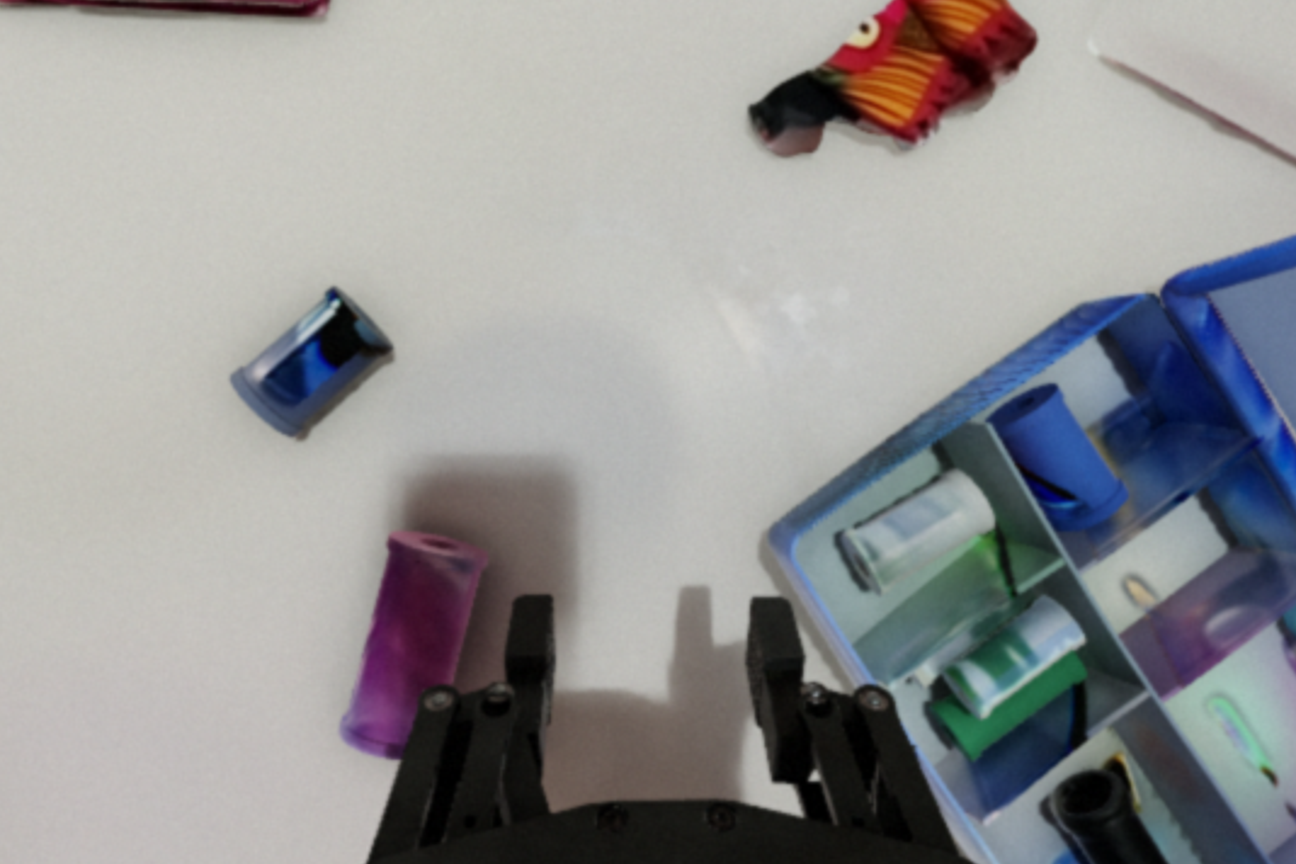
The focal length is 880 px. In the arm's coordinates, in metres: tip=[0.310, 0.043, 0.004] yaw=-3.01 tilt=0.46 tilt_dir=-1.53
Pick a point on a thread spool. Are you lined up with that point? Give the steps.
Thread spool: pixel (396, 641)
Where the gripper would land: (632, 578)
Error right in the image ≈ -0.059 m
Error up in the image ≈ -0.010 m
Image right, in the arm's axes = (cos(yaw), sin(yaw)) = (cos(-3.01), sin(-3.01)) = (-0.991, -0.131)
Image up, in the arm's axes = (-sin(yaw), cos(yaw)) = (0.131, -0.991)
Move = error right × image right + error up × image up = -0.059 × (-0.991, -0.131) + (-0.010) × (0.131, -0.991) = (0.057, 0.018) m
Goal = tip + move = (0.310, 0.043) + (0.057, 0.018) = (0.367, 0.061) m
Length of the move = √(0.057² + 0.018²) = 0.060 m
Lined up (within 0.02 m)? 0.060 ≥ 0.02, so no
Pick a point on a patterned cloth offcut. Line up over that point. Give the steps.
Patterned cloth offcut: pixel (950, 40)
Where the gripper would land: (632, 578)
Error right in the image ≈ 0.087 m
Error up in the image ≈ 0.149 m
Image right, in the arm's axes = (cos(yaw), sin(yaw)) = (cos(-3.01), sin(-3.01)) = (-0.991, -0.131)
Image up, in the arm's axes = (-sin(yaw), cos(yaw)) = (0.131, -0.991)
Move = error right × image right + error up × image up = 0.087 × (-0.991, -0.131) + 0.149 × (0.131, -0.991) = (-0.067, -0.159) m
Goal = tip + move = (0.310, 0.043) + (-0.067, -0.159) = (0.243, -0.116) m
Length of the move = √((-0.067)² + (-0.159)²) = 0.173 m
Lined up to begin with (within 0.02 m)? 0.173 ≥ 0.02, so no
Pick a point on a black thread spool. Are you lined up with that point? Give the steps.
Black thread spool: pixel (1107, 836)
Where the gripper would land: (632, 578)
Error right in the image ≈ 0.125 m
Error up in the image ≈ -0.065 m
Image right, in the arm's axes = (cos(yaw), sin(yaw)) = (cos(-3.01), sin(-3.01)) = (-0.991, -0.131)
Image up, in the arm's axes = (-sin(yaw), cos(yaw)) = (0.131, -0.991)
Move = error right × image right + error up × image up = 0.125 × (-0.991, -0.131) + (-0.065) × (0.131, -0.991) = (-0.132, 0.048) m
Goal = tip + move = (0.310, 0.043) + (-0.132, 0.048) = (0.178, 0.091) m
Length of the move = √((-0.132)² + 0.048²) = 0.140 m
Lined up (within 0.02 m)? 0.140 ≥ 0.02, so no
